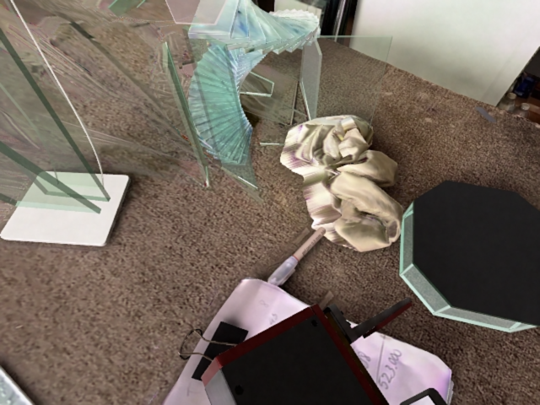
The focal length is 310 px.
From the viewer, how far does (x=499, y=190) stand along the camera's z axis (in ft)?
1.084

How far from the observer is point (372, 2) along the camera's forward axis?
3.745 ft

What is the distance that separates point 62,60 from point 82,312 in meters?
0.448

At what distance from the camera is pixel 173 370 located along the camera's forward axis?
0.288m

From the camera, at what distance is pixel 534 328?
0.979 ft

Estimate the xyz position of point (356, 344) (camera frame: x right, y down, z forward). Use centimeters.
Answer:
(7.9, 13.0, 28.3)

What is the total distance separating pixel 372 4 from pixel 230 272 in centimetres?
122.3

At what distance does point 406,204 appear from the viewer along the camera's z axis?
371 mm

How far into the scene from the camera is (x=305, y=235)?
0.354m

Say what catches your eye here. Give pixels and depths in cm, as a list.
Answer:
- clear glass structure (51, 180): 27.9 cm
- black binder clip (222, 344): 28.3 cm
- pen (316, 235): 34.2 cm
- spiral glass sculpture (323, 67): 31.7 cm
- beige cloth rag (350, 167): 31.5 cm

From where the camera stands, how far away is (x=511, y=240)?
11.86 inches

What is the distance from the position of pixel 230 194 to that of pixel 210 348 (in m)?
0.177

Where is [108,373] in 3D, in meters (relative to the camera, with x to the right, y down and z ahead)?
(-0.151, 0.160, 0.288)

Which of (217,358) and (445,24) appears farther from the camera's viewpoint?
(445,24)

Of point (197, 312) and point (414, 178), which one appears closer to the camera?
point (197, 312)

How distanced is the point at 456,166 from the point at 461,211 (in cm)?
10.5

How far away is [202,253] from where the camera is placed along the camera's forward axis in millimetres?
346

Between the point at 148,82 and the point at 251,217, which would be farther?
the point at 148,82
